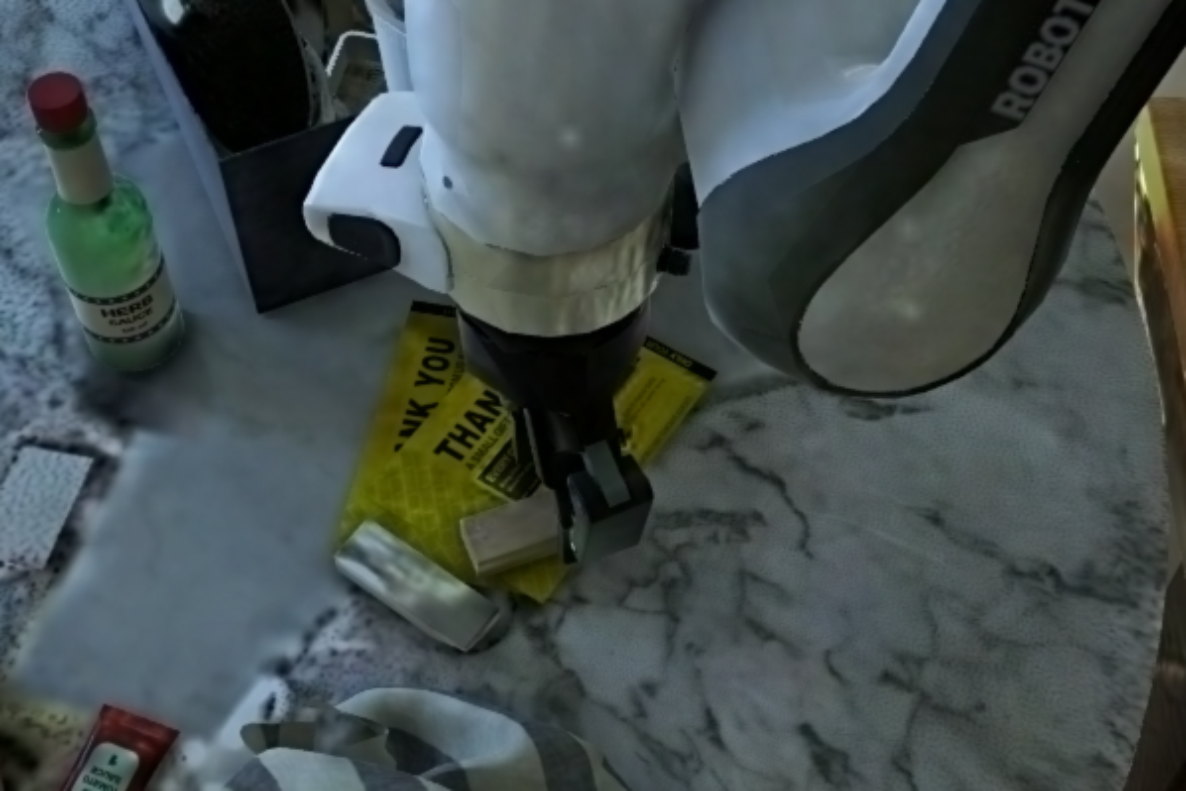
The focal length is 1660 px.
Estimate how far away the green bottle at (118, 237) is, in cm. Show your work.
Physical size ≈ 4.7 cm
Edge pixels: (55, 257), (154, 227)
Size in the image = sqrt((154 - 55)^2 + (257 - 227)^2) = 103 px
Depth = focal length * physical size / size in the image = 1660 * 4.7 / 103 = 75.7 cm
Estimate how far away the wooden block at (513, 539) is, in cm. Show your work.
Physical size ≈ 2.8 cm
Edge pixels: (502, 505), (522, 564)
Size in the image = sqrt((522 - 502)^2 + (564 - 505)^2) = 62 px
Depth = focal length * physical size / size in the image = 1660 * 2.8 / 62 = 75.0 cm
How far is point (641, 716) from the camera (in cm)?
71.1
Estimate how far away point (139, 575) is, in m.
0.761
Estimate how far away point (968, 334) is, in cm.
45.5
